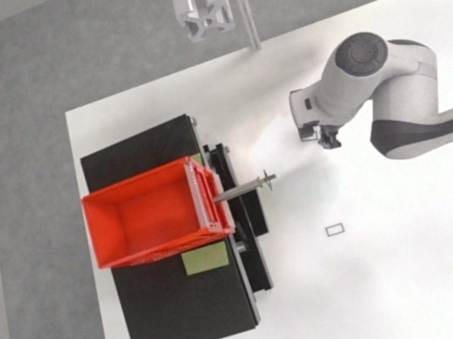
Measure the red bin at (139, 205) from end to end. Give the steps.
True span ≈ 17.6 cm
Opposite edges: (89, 234), (210, 192)
Span in the image = sqrt((210 - 89)^2 + (234 - 192)^2) = 128 px
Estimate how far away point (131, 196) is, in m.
0.552
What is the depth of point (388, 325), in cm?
79.3
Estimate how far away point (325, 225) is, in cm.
84.3
